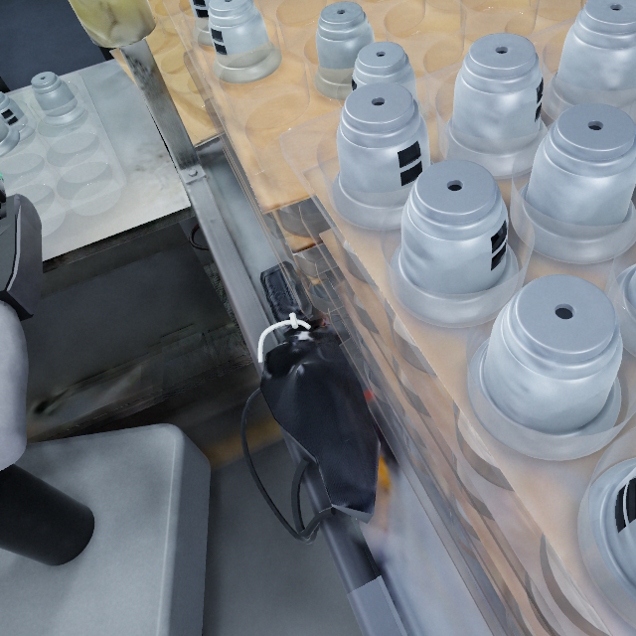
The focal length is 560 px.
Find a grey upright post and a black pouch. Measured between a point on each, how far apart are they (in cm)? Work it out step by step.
Grey upright post: at (169, 112), depth ≈ 92.9 cm
Black pouch: at (335, 425), depth ≈ 63.4 cm
Offset across the image ≈ 54.6 cm
Depth offset = 92.9 - 63.4 = 29.5 cm
Straight-line distance = √(offset across the image² + depth offset²) = √(54.6² + 29.5²) = 62.1 cm
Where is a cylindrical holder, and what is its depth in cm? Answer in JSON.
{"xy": [121, 3], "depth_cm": 72.5}
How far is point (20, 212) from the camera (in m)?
0.73
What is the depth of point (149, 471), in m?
1.25
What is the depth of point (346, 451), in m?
0.60
